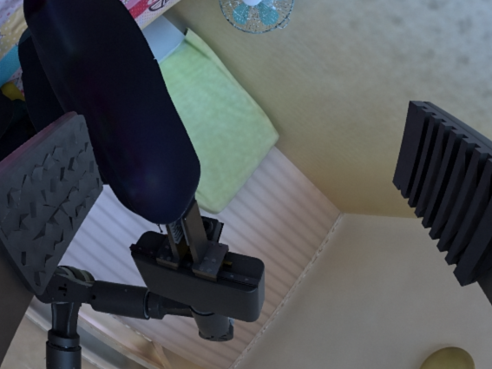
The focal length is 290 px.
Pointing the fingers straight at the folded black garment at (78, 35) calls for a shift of 10.6 cm to the left and 2.6 cm up.
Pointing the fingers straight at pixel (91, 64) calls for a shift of 9.6 cm to the left and 0.6 cm up.
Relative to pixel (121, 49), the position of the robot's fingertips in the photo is lower.
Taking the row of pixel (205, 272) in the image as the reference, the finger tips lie above it.
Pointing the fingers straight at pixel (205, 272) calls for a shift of 4.0 cm to the left and 18.8 cm down.
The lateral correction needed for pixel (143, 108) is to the left.
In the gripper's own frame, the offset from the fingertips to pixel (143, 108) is 7.1 cm to the left, 3.0 cm down and 12.3 cm forward.
